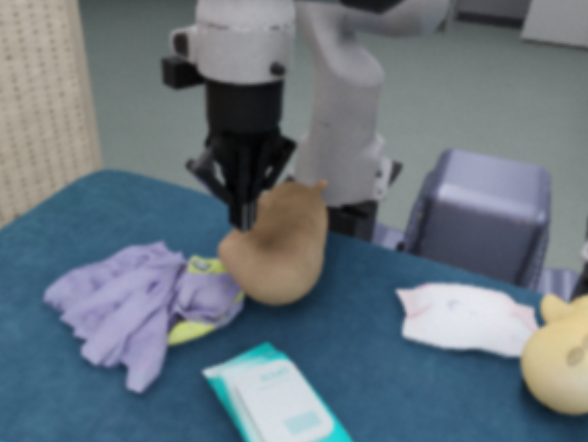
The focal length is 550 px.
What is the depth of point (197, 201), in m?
0.964
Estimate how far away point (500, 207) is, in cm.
92.8
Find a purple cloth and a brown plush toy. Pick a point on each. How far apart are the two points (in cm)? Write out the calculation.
Purple cloth: at (106, 294), depth ≈ 70.7 cm
Brown plush toy: at (285, 236), depth ≈ 68.5 cm
Offset across the image ≈ 24.1 cm
Depth offset = 70.7 - 68.5 = 2.2 cm
Distance = sqrt(offset across the image^2 + depth offset^2) = sqrt(24.1^2 + 2.2^2) = 24.2 cm
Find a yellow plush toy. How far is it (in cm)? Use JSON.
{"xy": [576, 356], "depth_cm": 56.9}
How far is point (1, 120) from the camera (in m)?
1.269
